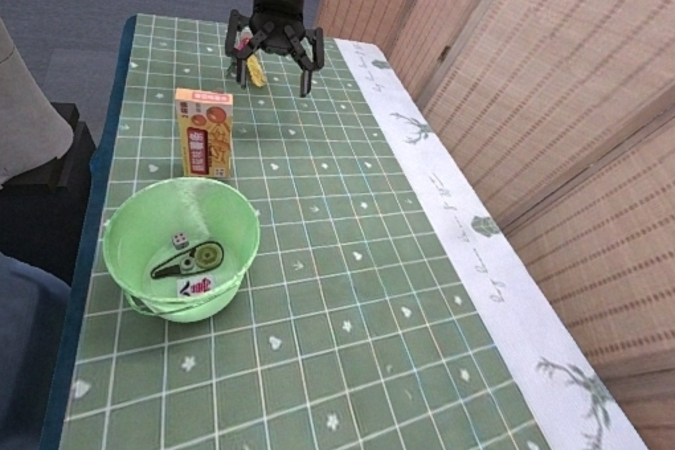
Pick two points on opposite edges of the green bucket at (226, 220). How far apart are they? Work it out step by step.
Real span ≈ 16.2 cm
Edge pixels: (181, 177), (181, 321)
Apparent span = 321 − 177 = 144 px
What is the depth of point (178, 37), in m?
0.738
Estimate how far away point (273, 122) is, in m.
0.634
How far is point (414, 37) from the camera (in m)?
1.089
